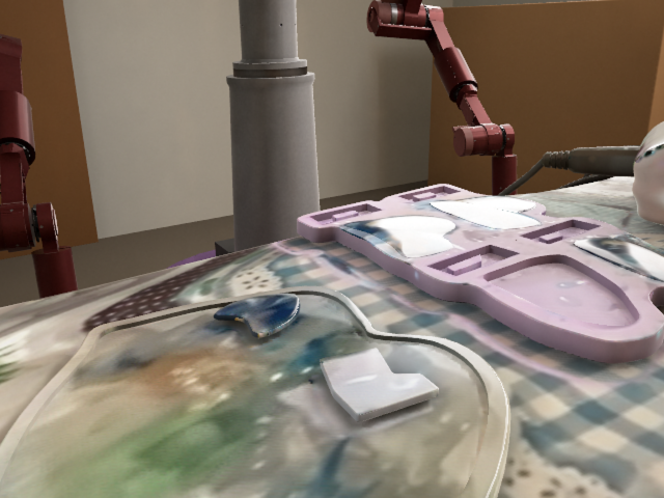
**Question:** Work out how far the purple silicone mould near (x=527, y=269) is from the resin charm casting near (x=645, y=261). Answer in a sentence.
**Answer:** The resin charm casting near (x=645, y=261) lies at a distance from the purple silicone mould near (x=527, y=269) of about 4.0 cm.

**Question:** Work out how far the blue resin casting near (x=268, y=309) is from the dark grey cord plug near (x=595, y=164). Answer in a sentence.
**Answer:** The dark grey cord plug near (x=595, y=164) lies at a distance from the blue resin casting near (x=268, y=309) of about 22.7 cm.

**Question:** Work out how far the surface at (x=107, y=130) is from the white angular flake near (x=354, y=385). Answer in a sentence.
**Answer:** The white angular flake near (x=354, y=385) lies at a distance from the surface at (x=107, y=130) of about 250.7 cm.

**Question:** Work out how far the surface at (x=28, y=230) is from the surface at (x=376, y=292). Answer in a sentence.
**Answer:** The surface at (x=376, y=292) lies at a distance from the surface at (x=28, y=230) of about 63.6 cm.

**Question:** Work out how far the surface at (x=10, y=187) is from the surface at (x=298, y=227). Answer in a sentence.
**Answer:** The surface at (x=298, y=227) lies at a distance from the surface at (x=10, y=187) of about 62.3 cm.

**Question:** Work out how far the surface at (x=258, y=121) is from the surface at (x=22, y=492). Answer in a sentence.
**Answer:** The surface at (x=22, y=492) lies at a distance from the surface at (x=258, y=121) of about 101.7 cm.

**Question:** Depth reading at the surface at (x=298, y=227)? Answer in a sentence.
**Answer:** The z-distance from the camera to the surface at (x=298, y=227) is 28.8 cm.

